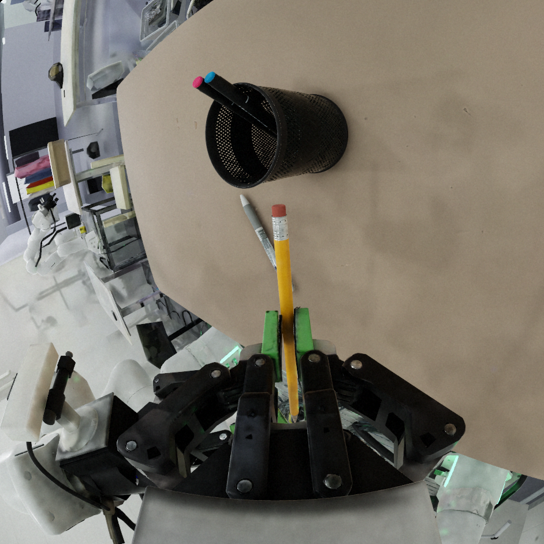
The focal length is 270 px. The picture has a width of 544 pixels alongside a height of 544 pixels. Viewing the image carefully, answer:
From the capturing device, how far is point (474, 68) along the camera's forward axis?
0.380ft

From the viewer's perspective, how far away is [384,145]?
199mm

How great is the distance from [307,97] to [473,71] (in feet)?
0.456

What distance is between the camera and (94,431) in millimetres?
133

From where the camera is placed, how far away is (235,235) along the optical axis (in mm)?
389

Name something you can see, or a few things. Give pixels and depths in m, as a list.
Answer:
- dark pen (237,97): 0.160 m
- pencil (287,305): 0.144 m
- black mesh pen holder (314,130): 0.181 m

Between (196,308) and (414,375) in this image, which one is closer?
(414,375)

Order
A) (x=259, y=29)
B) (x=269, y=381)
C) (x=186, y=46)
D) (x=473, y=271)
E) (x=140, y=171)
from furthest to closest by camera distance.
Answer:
(x=140, y=171) → (x=186, y=46) → (x=259, y=29) → (x=473, y=271) → (x=269, y=381)

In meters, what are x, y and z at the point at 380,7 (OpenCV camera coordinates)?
(0.091, -0.226, 0.133)

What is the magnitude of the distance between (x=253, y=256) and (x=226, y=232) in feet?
0.199

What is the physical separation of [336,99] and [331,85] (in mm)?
15

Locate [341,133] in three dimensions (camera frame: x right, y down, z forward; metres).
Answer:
(0.061, -0.124, 0.210)

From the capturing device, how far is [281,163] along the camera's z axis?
175 millimetres

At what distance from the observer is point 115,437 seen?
0.137 meters

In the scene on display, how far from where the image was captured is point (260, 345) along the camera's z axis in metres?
0.131

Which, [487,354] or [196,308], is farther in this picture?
[196,308]

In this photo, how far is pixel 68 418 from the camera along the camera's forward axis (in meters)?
0.125

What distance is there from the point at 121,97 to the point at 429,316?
76.0 centimetres
